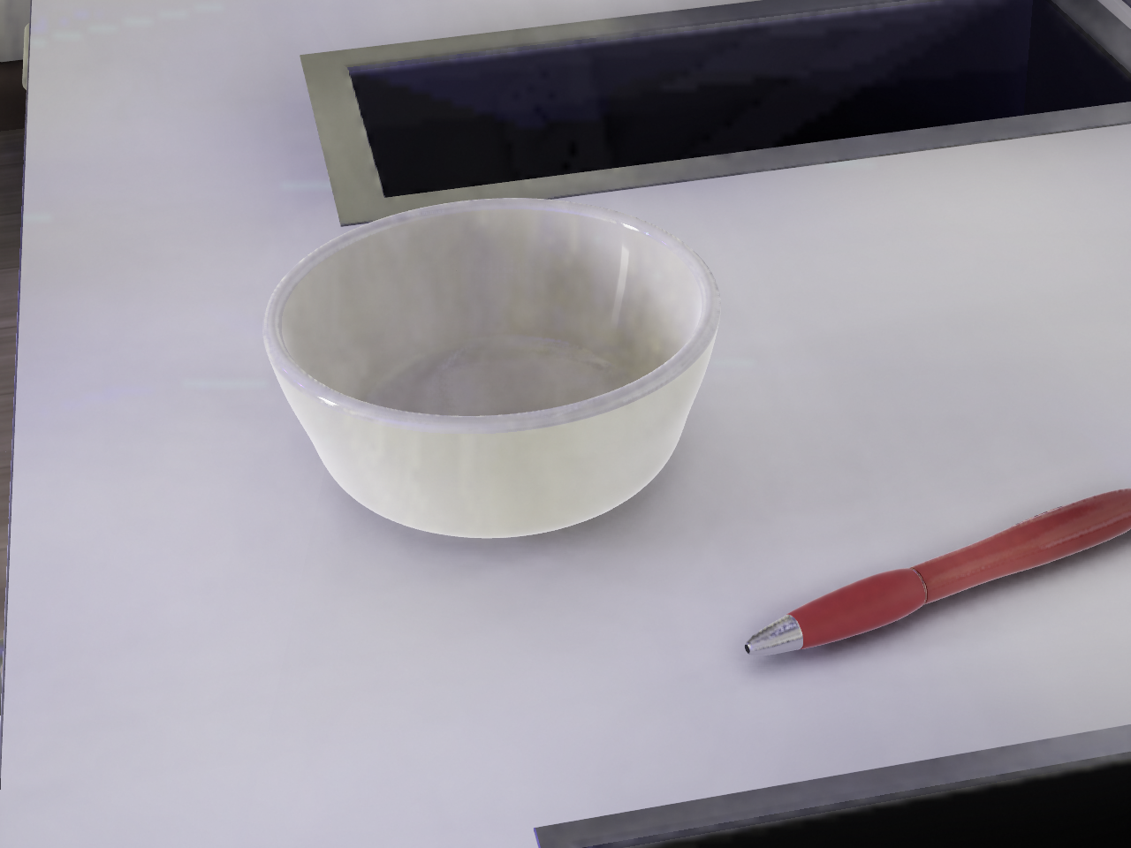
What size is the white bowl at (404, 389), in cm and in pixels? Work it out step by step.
Physical size ≈ 11.8 cm
Edge pixels: (273, 367), (706, 367)
Apparent size = 706 - 273 = 433 px
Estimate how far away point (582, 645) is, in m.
0.561
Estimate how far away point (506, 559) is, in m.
0.595
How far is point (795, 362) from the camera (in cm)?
67.8
